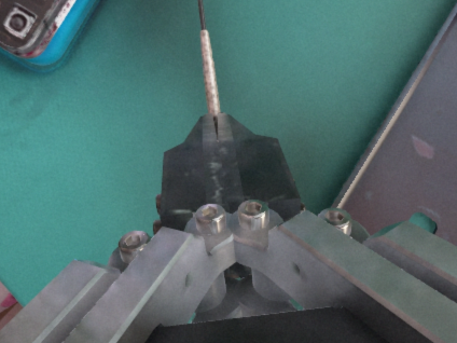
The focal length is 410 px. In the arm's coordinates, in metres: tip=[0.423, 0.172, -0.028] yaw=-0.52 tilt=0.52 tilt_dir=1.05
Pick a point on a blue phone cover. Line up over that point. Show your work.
Blue phone cover: at (79, 8)
Spot straight below the gripper: (214, 128)
Offset right in the picture ≈ -0.049 m
Offset up in the picture ≈ 0.055 m
Picture right, in the arm's axes = (cos(yaw), sin(yaw)) = (cos(-0.52), sin(-0.52)) = (0.868, -0.497)
Picture up, in the arm's axes = (-sin(yaw), cos(yaw)) = (0.497, 0.868)
Move = offset right × picture right + offset up × picture up = -0.049 × (0.868, -0.497) + 0.055 × (0.497, 0.868) = (-0.015, 0.072) m
Target = tip + move = (0.423, 0.172) + (-0.015, 0.072) = (0.408, 0.244) m
Distance to move = √((-0.015)² + 0.072²) = 0.074 m
Lined up before the move (within 0.02 m)? 0.074 ≥ 0.02, so no
